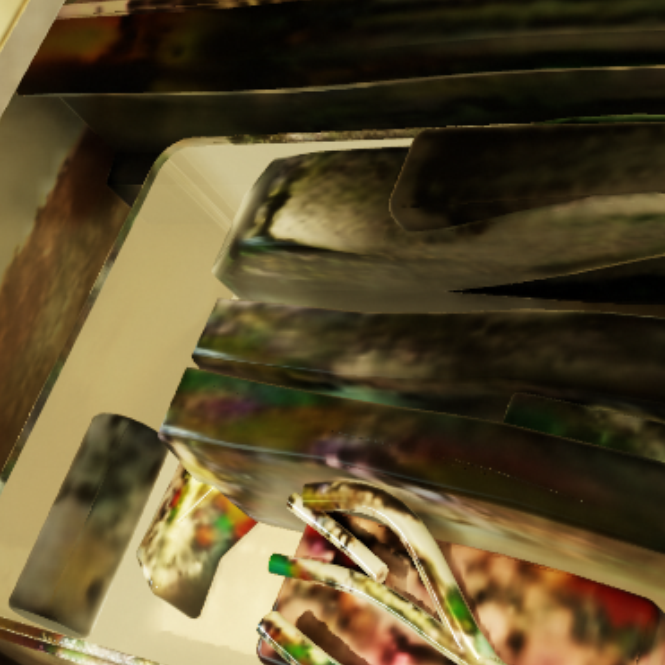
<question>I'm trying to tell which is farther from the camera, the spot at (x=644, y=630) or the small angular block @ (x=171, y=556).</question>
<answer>The small angular block @ (x=171, y=556).</answer>
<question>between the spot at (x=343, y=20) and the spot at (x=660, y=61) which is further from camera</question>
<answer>The spot at (x=343, y=20).</answer>
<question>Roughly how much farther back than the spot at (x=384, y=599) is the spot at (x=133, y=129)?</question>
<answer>Approx. 151 mm.</answer>
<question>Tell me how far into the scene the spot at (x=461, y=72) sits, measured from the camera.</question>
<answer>Approx. 310 mm.</answer>
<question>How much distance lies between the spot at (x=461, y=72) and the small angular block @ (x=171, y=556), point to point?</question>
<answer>Approx. 147 mm.</answer>
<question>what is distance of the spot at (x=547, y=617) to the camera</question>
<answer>Approx. 258 mm.</answer>
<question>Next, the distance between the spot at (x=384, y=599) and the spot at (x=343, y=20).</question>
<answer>Approx. 152 mm.</answer>
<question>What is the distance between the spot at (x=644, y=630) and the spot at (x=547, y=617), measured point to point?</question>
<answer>Approx. 20 mm.</answer>
